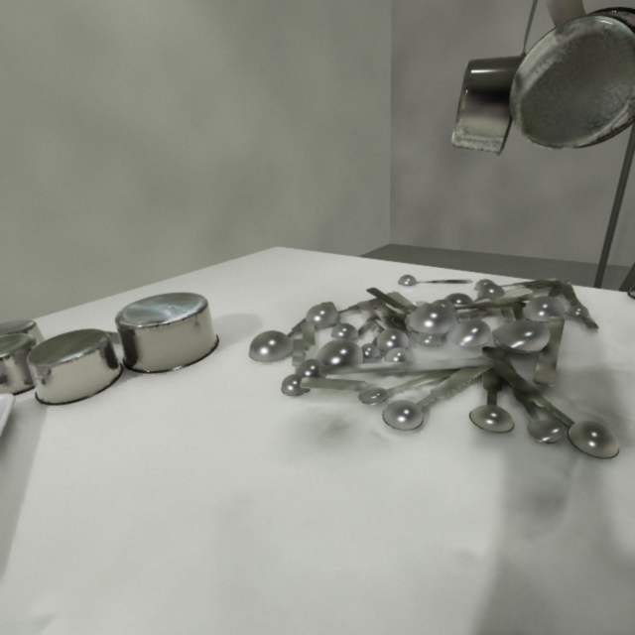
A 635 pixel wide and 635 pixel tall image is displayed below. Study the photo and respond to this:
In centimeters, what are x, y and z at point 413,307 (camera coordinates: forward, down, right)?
(40.1, -1.1, 10.5)

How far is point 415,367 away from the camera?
29.8 centimetres

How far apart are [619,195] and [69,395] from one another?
185.0 cm

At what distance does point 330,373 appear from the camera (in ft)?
0.97

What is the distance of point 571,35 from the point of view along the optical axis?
0.20m

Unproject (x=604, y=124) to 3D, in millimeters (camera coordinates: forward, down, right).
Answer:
(203, -107, 159)

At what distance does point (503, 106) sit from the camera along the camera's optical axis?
0.25 metres

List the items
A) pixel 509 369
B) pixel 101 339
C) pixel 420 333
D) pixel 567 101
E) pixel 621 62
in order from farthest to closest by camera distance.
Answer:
1. pixel 420 333
2. pixel 101 339
3. pixel 509 369
4. pixel 567 101
5. pixel 621 62

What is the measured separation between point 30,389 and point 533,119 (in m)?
0.45

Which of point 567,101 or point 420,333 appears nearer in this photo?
point 567,101

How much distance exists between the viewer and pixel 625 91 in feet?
0.63

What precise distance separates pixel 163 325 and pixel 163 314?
0.02 metres

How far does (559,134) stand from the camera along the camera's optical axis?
0.22 m

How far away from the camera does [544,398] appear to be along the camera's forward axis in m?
0.26

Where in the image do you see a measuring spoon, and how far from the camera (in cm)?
(584, 437), 22.1 cm

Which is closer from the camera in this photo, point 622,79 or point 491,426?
point 622,79

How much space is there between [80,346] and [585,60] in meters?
0.40

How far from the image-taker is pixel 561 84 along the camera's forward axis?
20.9 cm
